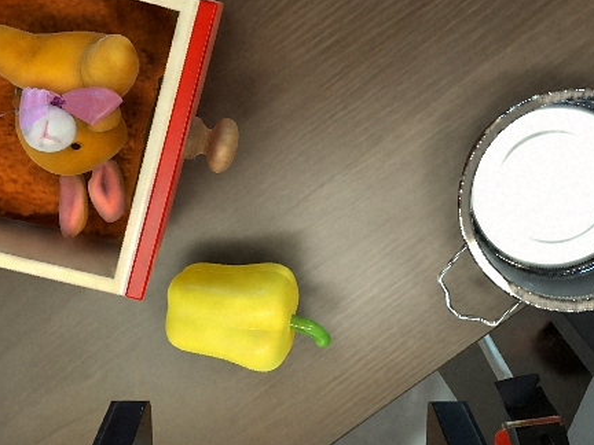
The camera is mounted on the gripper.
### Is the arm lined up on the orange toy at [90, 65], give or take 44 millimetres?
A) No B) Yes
A)

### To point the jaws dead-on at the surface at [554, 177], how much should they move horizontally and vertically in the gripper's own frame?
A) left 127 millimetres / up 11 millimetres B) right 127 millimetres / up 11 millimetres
B)

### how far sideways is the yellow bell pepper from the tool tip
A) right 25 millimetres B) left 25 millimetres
B)

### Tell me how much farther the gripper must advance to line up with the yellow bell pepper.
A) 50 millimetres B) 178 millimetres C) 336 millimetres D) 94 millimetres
B)

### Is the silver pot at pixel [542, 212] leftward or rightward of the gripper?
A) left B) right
B)

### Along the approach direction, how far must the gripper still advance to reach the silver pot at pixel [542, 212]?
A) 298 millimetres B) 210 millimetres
B)

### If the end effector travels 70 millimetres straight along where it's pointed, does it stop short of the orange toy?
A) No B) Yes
B)

